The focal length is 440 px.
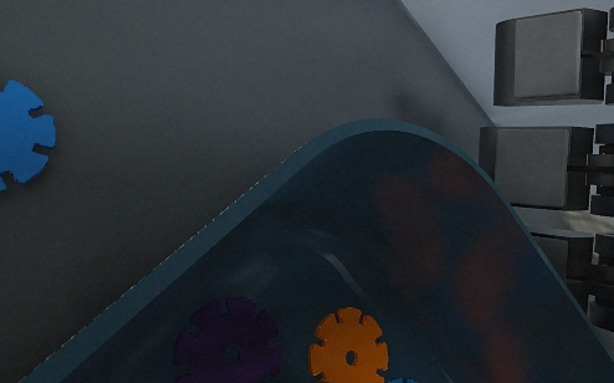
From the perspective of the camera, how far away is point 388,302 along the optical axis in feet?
0.53

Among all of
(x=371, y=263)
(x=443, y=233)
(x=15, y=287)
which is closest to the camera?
(x=15, y=287)

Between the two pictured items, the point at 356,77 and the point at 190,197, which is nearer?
the point at 190,197

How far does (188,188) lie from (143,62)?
0.04 m

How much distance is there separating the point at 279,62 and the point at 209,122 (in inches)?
1.62

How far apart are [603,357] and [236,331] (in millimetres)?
108

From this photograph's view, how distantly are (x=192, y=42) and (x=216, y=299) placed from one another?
8.6cm

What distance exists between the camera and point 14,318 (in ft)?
0.35

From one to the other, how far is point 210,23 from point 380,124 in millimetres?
91

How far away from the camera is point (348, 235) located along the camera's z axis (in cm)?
15.4

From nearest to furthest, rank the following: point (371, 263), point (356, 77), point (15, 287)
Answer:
point (15, 287) → point (371, 263) → point (356, 77)

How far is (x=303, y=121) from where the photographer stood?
0.17 m

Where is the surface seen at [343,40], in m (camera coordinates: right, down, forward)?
(0.016, -0.067, 0.193)

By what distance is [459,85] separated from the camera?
0.767 ft

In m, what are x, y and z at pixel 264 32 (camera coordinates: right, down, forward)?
(-0.016, -0.061, 0.170)

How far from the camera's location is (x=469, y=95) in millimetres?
236

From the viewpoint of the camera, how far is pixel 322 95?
178mm

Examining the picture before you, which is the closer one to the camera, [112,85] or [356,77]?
[112,85]

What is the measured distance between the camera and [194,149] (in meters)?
0.14

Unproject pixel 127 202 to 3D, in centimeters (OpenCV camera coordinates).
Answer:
(-5.0, 0.3, 12.8)

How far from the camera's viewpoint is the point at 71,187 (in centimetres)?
12.1

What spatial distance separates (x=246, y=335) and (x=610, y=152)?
0.432 ft
